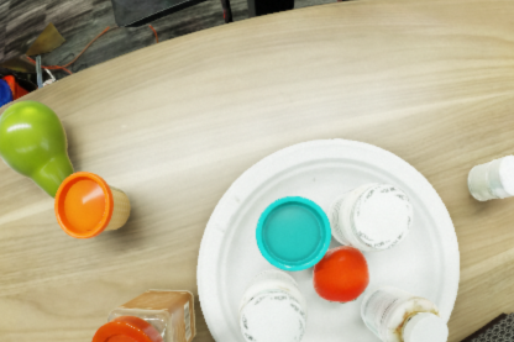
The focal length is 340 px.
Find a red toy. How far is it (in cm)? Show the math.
Location: (350, 279)
Endpoints: (312, 274), (369, 274)
Size in pixels = 369 - 312 = 57 px
Actual size ~ 4.2 cm
Distance from the camera = focal length * actual size / size in pixels = 340 * 4.2 / 57 = 25.1 cm
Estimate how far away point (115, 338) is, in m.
0.170
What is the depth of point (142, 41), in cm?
143.6
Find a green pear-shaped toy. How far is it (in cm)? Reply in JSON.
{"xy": [22, 147], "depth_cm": 23.1}
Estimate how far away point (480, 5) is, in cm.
31.1
